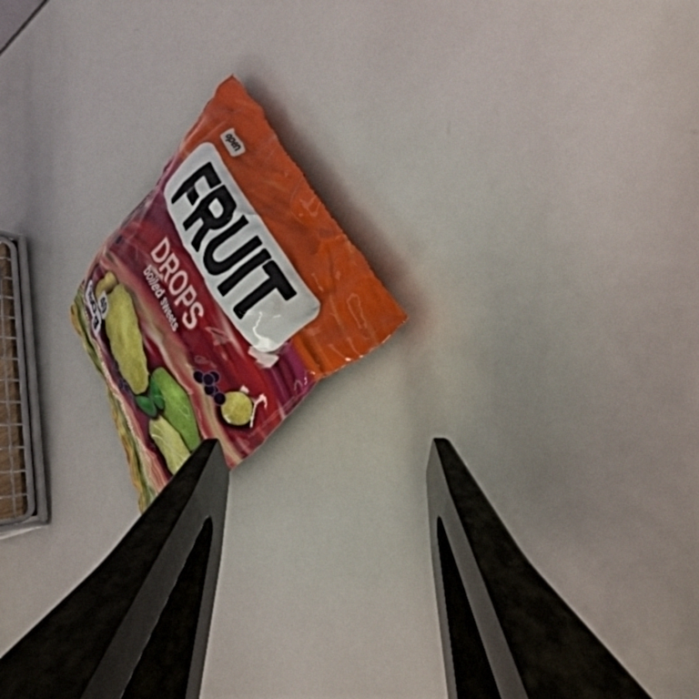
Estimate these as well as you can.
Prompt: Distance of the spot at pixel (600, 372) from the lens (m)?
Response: 0.126 m.

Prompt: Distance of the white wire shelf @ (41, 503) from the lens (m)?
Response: 0.289 m.

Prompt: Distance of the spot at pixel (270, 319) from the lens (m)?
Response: 0.163 m.

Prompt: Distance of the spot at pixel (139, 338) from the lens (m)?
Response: 0.194 m.

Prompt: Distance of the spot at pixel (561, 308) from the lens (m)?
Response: 0.133 m.

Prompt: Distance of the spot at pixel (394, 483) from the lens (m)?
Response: 0.159 m.

